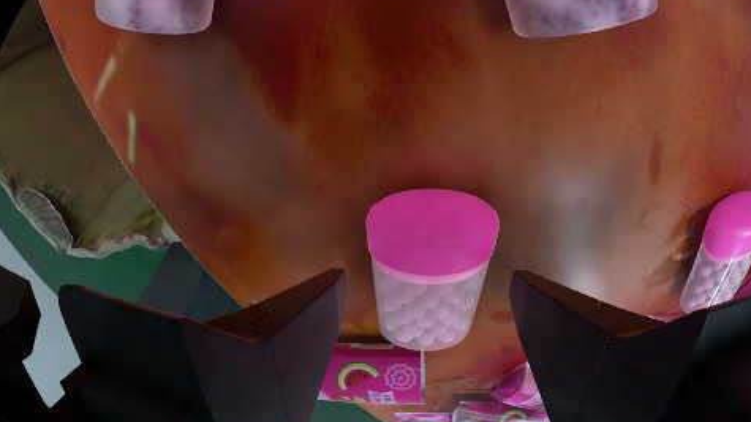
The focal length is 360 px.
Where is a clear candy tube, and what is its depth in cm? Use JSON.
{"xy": [419, 291], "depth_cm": 9.8}
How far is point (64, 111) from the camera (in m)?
0.329
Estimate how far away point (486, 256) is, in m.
0.095
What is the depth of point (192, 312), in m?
0.209
